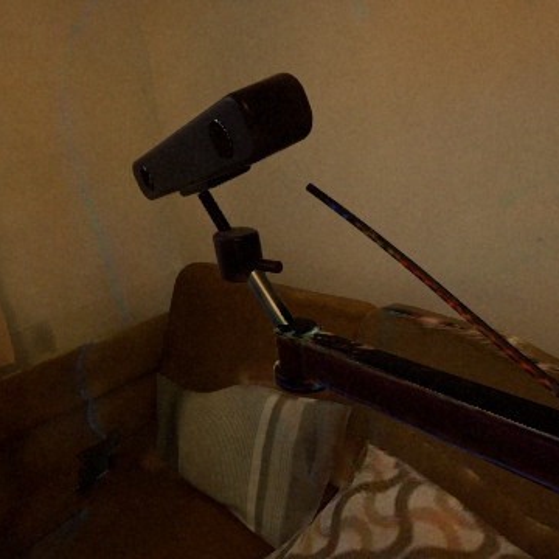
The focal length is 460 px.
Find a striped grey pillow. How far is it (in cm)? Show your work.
Position in the image: (264, 471)
Edges: (227, 510), (255, 385)
Span in the image = √((255 − 227)² + (510 − 385)²) = 128 px
True span ≈ 29.1 cm
Distance from the camera = focal length × true span ÷ span in the image = 460 × 29.1 ÷ 128 = 104.6 cm
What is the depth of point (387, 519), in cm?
73.6
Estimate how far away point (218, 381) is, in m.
1.330
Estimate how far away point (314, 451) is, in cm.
93.5
